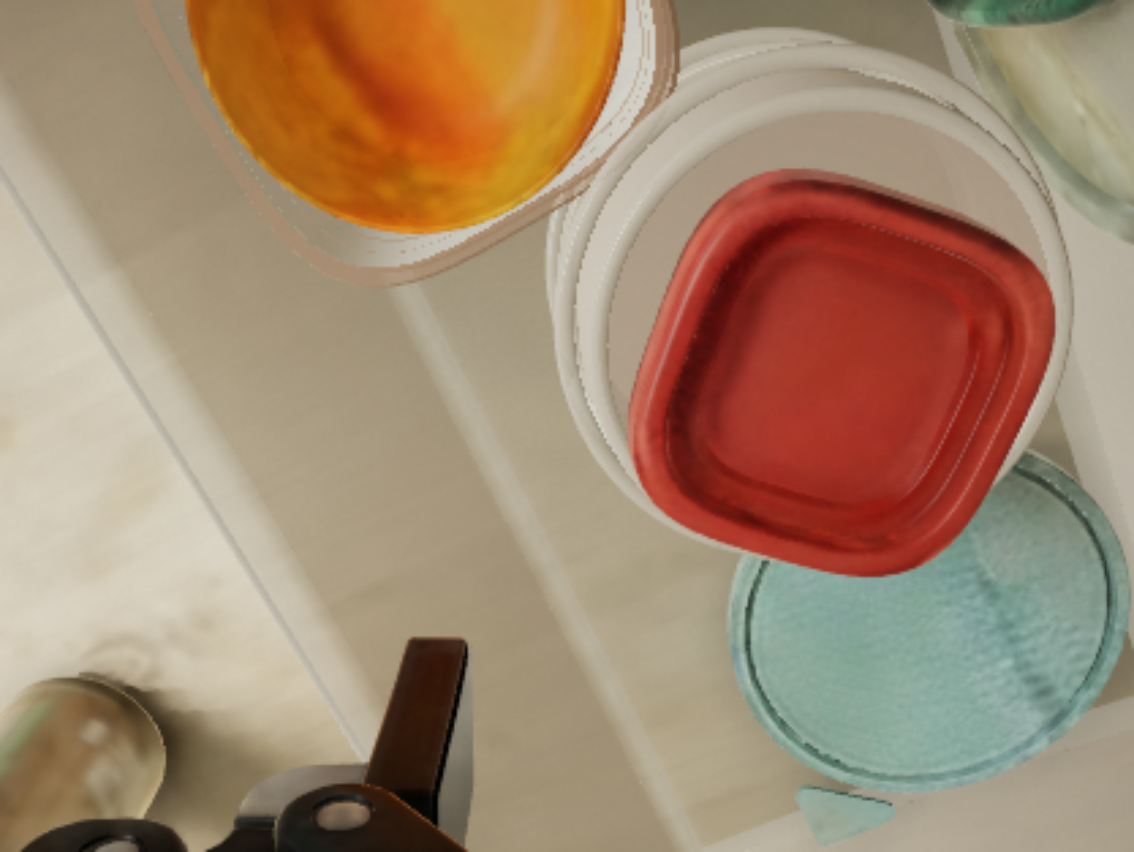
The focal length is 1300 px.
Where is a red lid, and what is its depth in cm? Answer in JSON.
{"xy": [757, 398], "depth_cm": 23.0}
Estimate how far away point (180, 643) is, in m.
0.355
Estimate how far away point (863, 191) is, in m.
0.207
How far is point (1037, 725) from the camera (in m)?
0.344
